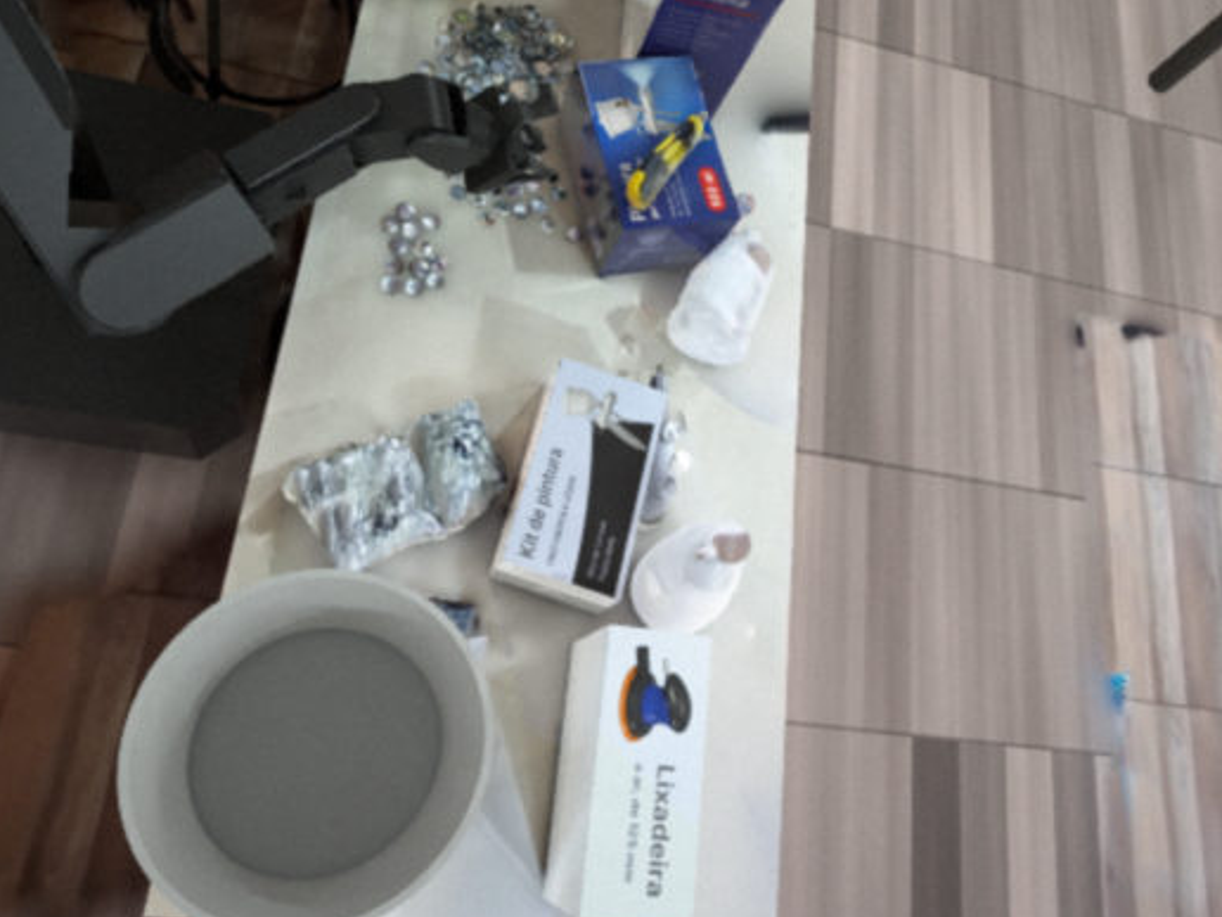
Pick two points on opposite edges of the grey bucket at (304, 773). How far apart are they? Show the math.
True span ≈ 26.5 cm
Edges: (120, 747), (492, 747)
Span in the image = 492 − 120 = 372 px
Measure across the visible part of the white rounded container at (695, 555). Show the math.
True span ≈ 9.0 cm
Edges: (660, 541), (725, 606)
Span in the image = √((725 − 660)² + (606 − 541)²) = 92 px
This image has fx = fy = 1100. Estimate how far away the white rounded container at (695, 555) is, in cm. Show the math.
Depth = focal length × true span / span in the image = 1100 × 9.0 / 92 = 107.6 cm
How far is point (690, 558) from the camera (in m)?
1.041
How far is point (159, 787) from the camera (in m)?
0.878
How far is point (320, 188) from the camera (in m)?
1.068
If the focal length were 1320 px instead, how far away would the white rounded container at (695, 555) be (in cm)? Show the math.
Depth = focal length × true span / span in the image = 1320 × 9.0 / 92 = 129.1 cm
